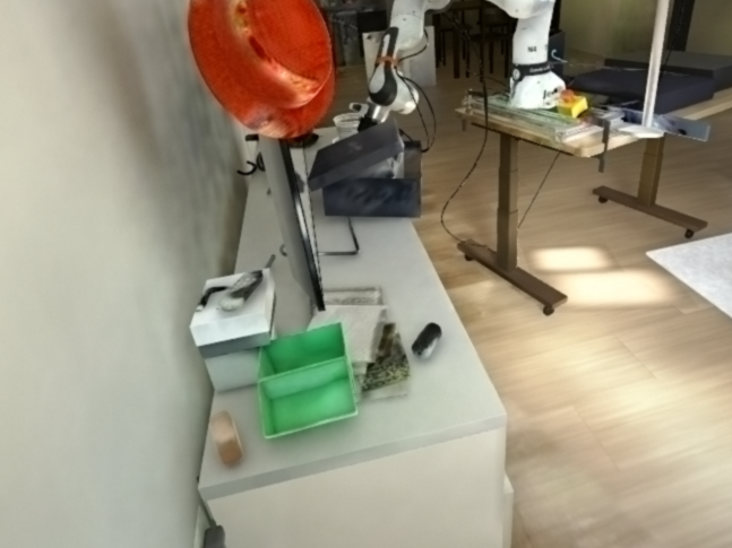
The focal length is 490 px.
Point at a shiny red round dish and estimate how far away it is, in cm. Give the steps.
Position in the image: (276, 42)
Edges: (202, 76), (322, 16)
Size in pixels = sqrt((322 - 202)^2 + (76 - 16)^2) = 134 px
Actual size: about 18.9 cm
Distance = focal length * actual size / size in pixels = 490 * 18.9 / 134 = 69.1 cm
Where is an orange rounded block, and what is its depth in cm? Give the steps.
Position in the image: (224, 434)
Edges: (217, 412), (234, 463)
Size in pixels = sqrt((234 - 217)^2 + (463 - 412)^2) = 54 px
Actual size: about 7.4 cm
Distance = focal length * actual size / size in pixels = 490 * 7.4 / 54 = 67.1 cm
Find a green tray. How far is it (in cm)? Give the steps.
Position in the image: (307, 390)
Edges: (259, 391), (351, 368)
Size in pixels = sqrt((351 - 259)^2 + (391 - 368)^2) = 95 px
Actual size: about 14.2 cm
Distance = focal length * actual size / size in pixels = 490 * 14.2 / 95 = 73.2 cm
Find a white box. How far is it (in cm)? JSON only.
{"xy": [214, 331], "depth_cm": 76.1}
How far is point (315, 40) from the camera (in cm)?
70.2
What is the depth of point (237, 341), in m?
0.780
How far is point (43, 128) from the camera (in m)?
0.473
